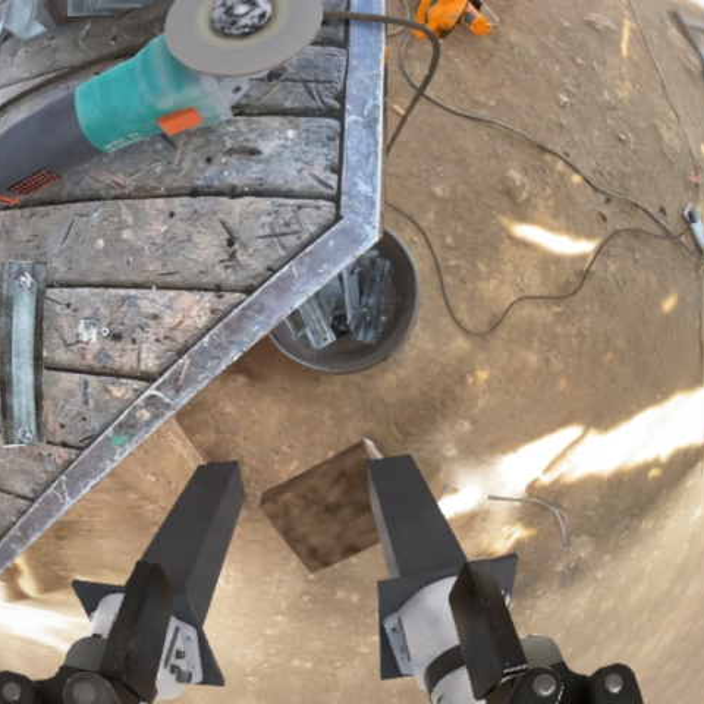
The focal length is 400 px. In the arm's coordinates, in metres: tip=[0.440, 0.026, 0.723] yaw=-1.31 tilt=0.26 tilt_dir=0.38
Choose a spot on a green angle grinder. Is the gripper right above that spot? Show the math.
Green angle grinder: pixel (192, 41)
Where the gripper would land: (314, 325)
Gap right in the picture ≈ -0.073 m
Gap up in the picture ≈ 0.237 m
Picture right, in the arm's axes = (cos(yaw), sin(yaw)) = (cos(-1.31), sin(-1.31)) = (0.258, -0.966)
Picture up, in the arm's axes = (-sin(yaw), cos(yaw)) = (0.966, 0.258)
Move = gap right · picture right + gap up · picture up = -0.073 · (0.258, -0.966) + 0.237 · (0.966, 0.258) = (0.210, 0.132) m
Goal = tip + move = (0.440, 0.026) + (0.210, 0.132) = (0.650, 0.158) m
Distance to move = √(0.210² + 0.132²) = 0.248 m
Lined up (within 0.02 m)? 0.248 ≥ 0.02, so no
